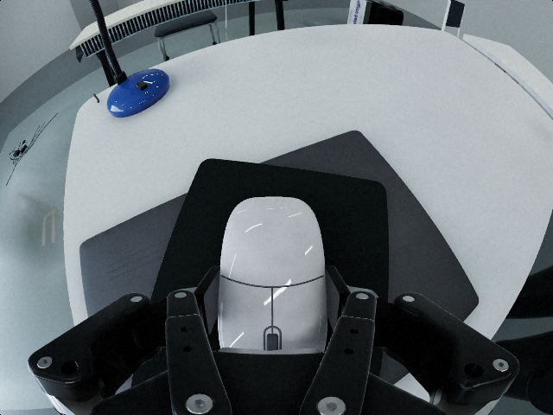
Query: Figure out whether the blue desk lamp at pixel 133,88 or the gray notebook at pixel 412,246 is nearer the camera. Answer in a sentence.
Result: Between the gray notebook at pixel 412,246 and the blue desk lamp at pixel 133,88, the one more in the foreground is the gray notebook.
Query: The table at pixel 489,50 — depth? (in cm) Answer in a sentence.
Result: The table at pixel 489,50 is at a depth of 59.6 centimeters.
Query: In this picture, how far from the camera is the point at 518,286? (in cm) Answer in a sentence.
Result: The point at 518,286 is at a depth of 15.4 centimeters.
Query: In terms of distance to the camera, which is greater: the white mouse at pixel 259,263 or the point at 345,112? Answer in a sentence.
Result: From the camera's viewpoint, the farther of the white mouse at pixel 259,263 and the point at 345,112 is the point at 345,112.
Query: What's the distance to the point at 405,342 from the camera position? (in cm) Answer in a sentence.
Result: The depth at the point at 405,342 is 7.5 centimeters.
Query: Looking at this photo, what's the depth of the point at 399,233? (in cm) Answer in a sentence.
Result: Seen from the camera, the point at 399,233 lies at a depth of 17.2 centimeters.
Query: Let me check the distance from the blue desk lamp at pixel 133,88 to the table at pixel 489,50. (in cm) Answer in a sentence.
Result: Going straight from the blue desk lamp at pixel 133,88 to the table at pixel 489,50 covers 133.8 centimeters.
